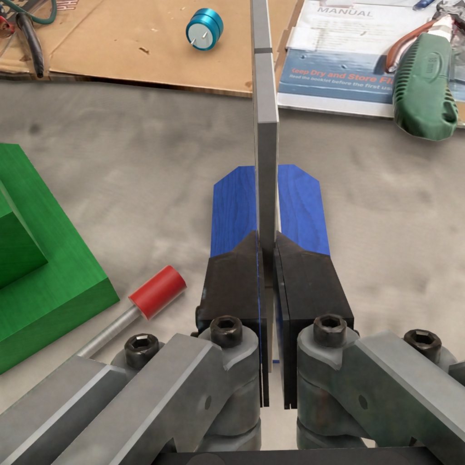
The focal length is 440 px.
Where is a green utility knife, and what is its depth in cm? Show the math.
Location: (414, 97)
Endpoints: (393, 79), (449, 77)
Apparent size = √((449 − 393)² + (79 − 77)²) = 56 px
Real size ≈ 3.6 cm
Distance from the camera = focal length × real size ÷ apparent size = 440 × 3.6 ÷ 56 = 28.3 cm
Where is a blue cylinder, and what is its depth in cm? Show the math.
Location: (200, 28)
Endpoints: (190, 20), (219, 38)
Apparent size = √((219 − 190)² + (38 − 20)²) = 34 px
Real size ≈ 2.7 cm
Distance from the camera = focal length × real size ÷ apparent size = 440 × 2.7 ÷ 34 = 34.9 cm
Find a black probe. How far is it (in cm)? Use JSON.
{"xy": [35, 46], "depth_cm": 37.4}
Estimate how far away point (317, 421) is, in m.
0.072
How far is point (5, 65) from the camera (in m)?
0.375
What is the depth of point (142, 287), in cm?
22.3
